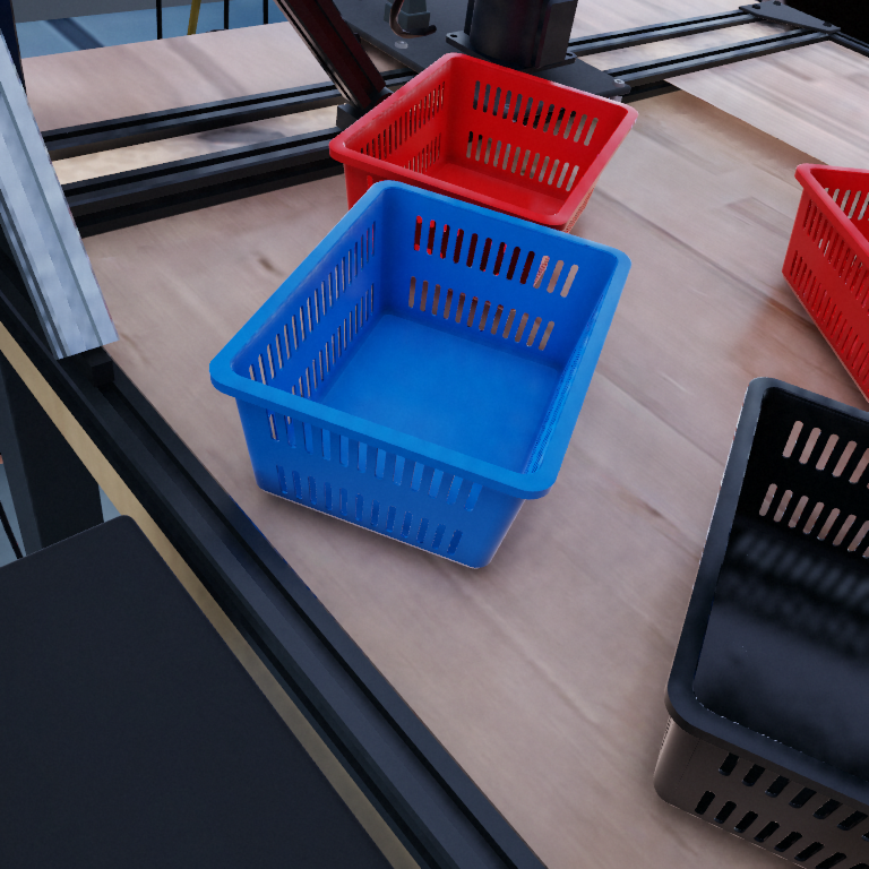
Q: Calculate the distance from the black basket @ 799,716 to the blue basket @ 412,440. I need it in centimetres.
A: 15.6 centimetres.
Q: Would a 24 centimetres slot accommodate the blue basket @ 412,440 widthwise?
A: Yes.
